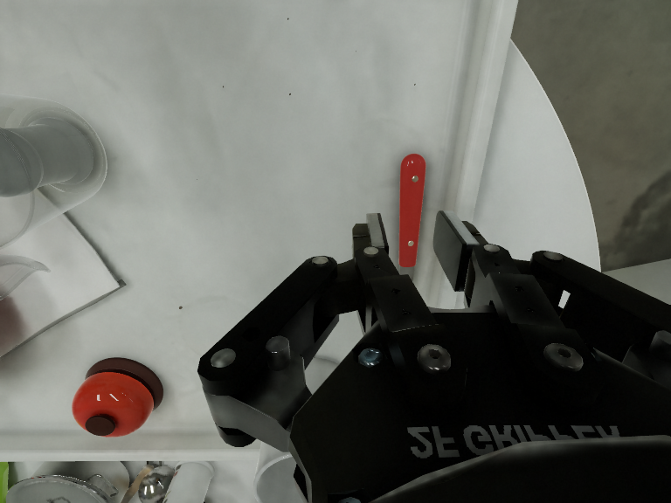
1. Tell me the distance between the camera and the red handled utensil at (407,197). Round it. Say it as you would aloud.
Twenty-five centimetres.
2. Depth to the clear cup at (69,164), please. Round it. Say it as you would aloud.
Nineteen centimetres.
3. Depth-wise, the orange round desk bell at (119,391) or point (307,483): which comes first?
Point (307,483).
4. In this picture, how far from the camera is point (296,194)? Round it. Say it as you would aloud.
Twenty-six centimetres.
